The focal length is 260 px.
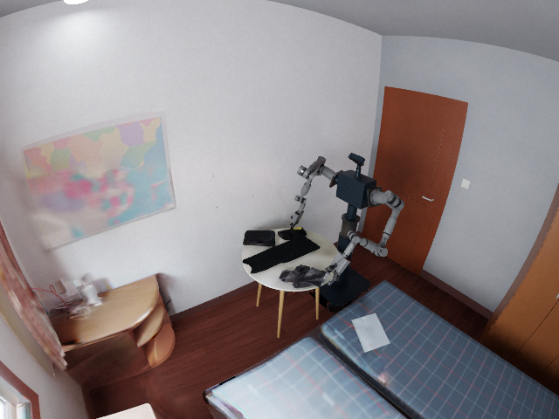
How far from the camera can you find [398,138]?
2677 millimetres

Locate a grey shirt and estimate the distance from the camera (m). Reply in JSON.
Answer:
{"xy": [306, 273], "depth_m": 1.826}

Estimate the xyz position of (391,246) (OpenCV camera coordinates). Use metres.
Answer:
(1.464, 0.484, 3.165)

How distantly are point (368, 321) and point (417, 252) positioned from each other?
157.4 centimetres

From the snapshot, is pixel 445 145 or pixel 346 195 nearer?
pixel 346 195

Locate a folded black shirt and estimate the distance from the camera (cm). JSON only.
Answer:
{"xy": [260, 240], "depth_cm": 215.9}

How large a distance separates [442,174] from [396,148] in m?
0.617

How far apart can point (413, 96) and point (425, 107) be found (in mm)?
197

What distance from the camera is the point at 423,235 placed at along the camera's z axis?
2.734 m

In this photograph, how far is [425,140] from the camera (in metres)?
2.405

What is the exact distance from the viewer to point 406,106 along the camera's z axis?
2.478m

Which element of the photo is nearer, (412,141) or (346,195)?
(346,195)

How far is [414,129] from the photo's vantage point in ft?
8.135

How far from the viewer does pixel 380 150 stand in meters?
2.964

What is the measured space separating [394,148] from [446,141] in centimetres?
66.3

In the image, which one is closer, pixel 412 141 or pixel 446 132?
pixel 446 132

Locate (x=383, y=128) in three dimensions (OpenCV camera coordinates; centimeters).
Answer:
(124.0, -96.0, 282.9)

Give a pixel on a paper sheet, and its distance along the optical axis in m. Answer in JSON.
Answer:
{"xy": [369, 325], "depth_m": 1.675}

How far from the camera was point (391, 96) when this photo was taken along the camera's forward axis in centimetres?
258.4

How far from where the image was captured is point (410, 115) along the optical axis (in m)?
2.469
